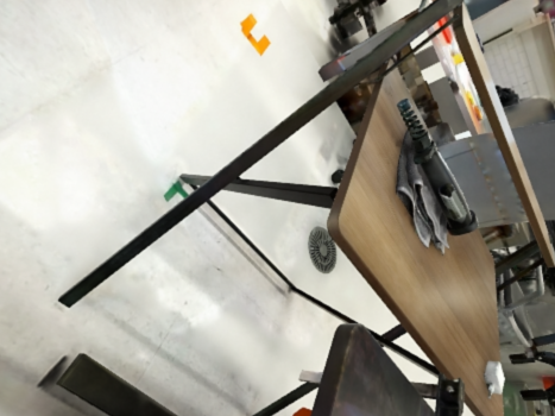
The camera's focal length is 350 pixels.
> What's the as-the-crow-flies distance from the white charger at 492,377 to point 210,290?
Approximately 762 mm.
> From this vantage point, how far off is the white charger at 492,377?
About 631 mm.
> So how far away from us is point 389,252 in this picture?
About 468 mm.
> Find the distance between point 443,184 and the camera.
Estimated at 563 mm.
> Between point 513,199 and point 210,290, which is further from where the shot was taken?
My answer is point 513,199.
